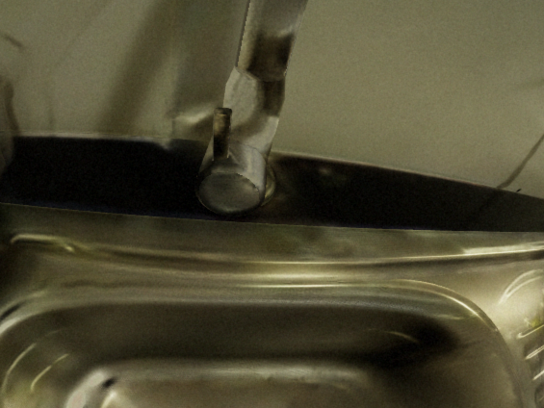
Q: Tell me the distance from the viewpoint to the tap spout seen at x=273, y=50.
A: 0.121 m
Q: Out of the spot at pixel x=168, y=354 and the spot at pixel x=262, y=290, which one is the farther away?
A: the spot at pixel x=168, y=354
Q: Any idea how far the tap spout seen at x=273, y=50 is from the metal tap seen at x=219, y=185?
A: 0.072 m
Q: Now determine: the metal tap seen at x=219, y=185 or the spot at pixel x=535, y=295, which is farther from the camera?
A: the spot at pixel x=535, y=295
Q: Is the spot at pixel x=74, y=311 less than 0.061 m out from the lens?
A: no
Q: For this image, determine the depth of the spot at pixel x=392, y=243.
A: 0.200 m
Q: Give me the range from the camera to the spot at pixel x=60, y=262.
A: 0.145 m
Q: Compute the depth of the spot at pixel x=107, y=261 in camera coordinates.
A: 0.153 m
